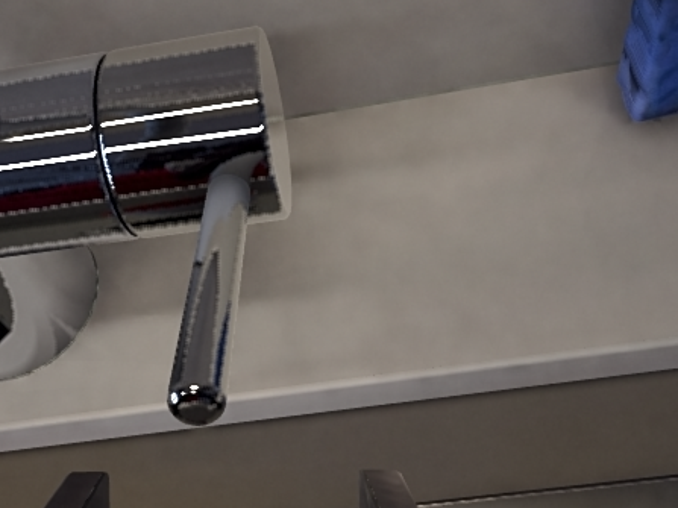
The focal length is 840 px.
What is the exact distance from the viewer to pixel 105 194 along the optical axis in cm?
17.0

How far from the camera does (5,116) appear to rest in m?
0.168

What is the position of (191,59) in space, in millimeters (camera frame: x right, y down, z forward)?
(-30, -40, 169)

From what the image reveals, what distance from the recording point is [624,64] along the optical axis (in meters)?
0.249

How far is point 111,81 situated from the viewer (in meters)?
0.169

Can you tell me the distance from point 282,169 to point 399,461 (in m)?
0.156

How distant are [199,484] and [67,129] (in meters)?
0.181

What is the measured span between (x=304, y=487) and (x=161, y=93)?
0.204 metres

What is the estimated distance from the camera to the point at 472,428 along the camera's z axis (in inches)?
10.96

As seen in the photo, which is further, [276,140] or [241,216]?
[276,140]

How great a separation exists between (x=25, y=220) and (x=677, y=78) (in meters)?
0.176

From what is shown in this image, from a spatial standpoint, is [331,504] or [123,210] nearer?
[123,210]

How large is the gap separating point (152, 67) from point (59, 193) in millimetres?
32

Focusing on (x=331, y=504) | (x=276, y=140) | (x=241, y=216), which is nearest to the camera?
(x=241, y=216)

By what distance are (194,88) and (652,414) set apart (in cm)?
19.5

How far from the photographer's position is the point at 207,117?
0.165 m

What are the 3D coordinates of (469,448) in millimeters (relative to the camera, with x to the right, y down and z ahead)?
(45, 67, 299)

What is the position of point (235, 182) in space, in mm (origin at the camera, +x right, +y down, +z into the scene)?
(-21, -14, 166)

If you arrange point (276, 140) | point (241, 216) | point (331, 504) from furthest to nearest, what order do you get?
point (331, 504) > point (276, 140) > point (241, 216)

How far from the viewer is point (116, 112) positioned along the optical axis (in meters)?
0.166

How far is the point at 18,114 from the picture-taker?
0.550ft

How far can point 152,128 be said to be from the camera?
166mm

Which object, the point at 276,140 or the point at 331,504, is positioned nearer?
the point at 276,140
